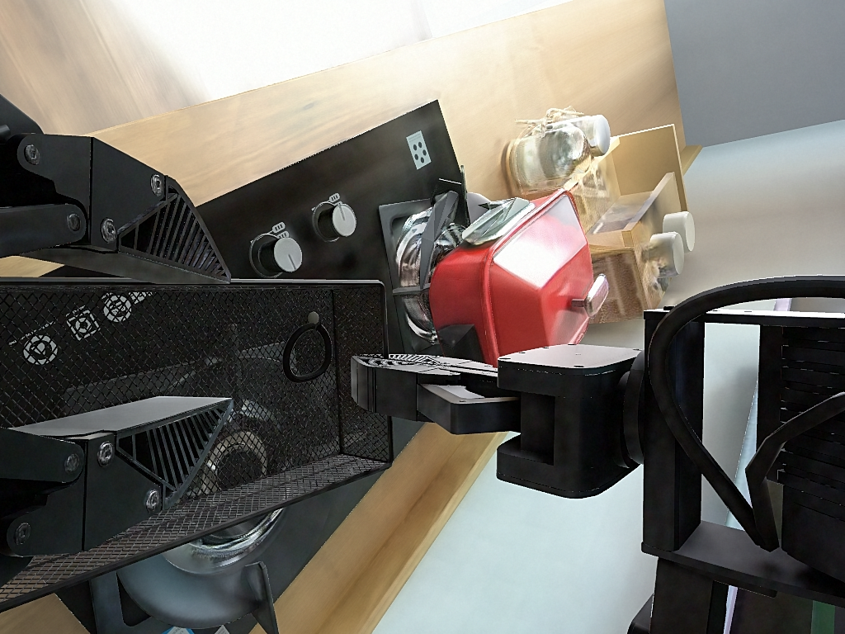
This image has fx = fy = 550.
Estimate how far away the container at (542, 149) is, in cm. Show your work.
True size ≈ 8.5 cm
Endpoints: (539, 133), (549, 180)
Size in the image = √((549 - 539)² + (180 - 133)²) = 48 px
Depth = focal length · true size / size in the image = 550 · 8.5 / 48 = 97.4 cm
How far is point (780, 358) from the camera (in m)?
0.249
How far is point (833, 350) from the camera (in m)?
0.182
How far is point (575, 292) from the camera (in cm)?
72.3
